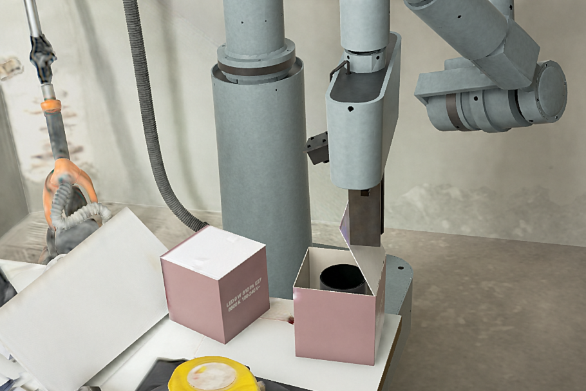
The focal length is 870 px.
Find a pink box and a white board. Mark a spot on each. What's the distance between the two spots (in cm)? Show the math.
Pink box: pixel (350, 329), depth ≈ 92.1 cm
White board: pixel (52, 328), depth ≈ 95.1 cm
Difference in the image plane ≈ 32.0 cm
Depth difference = 95.1 − 92.1 = 3.0 cm
Straight-line distance = √(difference in the image plane² + depth difference²) = √(32.0² + 3.0²) = 32.1 cm
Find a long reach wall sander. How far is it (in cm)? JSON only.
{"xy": [40, 52], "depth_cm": 238.6}
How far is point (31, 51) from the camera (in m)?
2.396
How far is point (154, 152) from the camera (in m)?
2.584
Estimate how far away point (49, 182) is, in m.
2.505
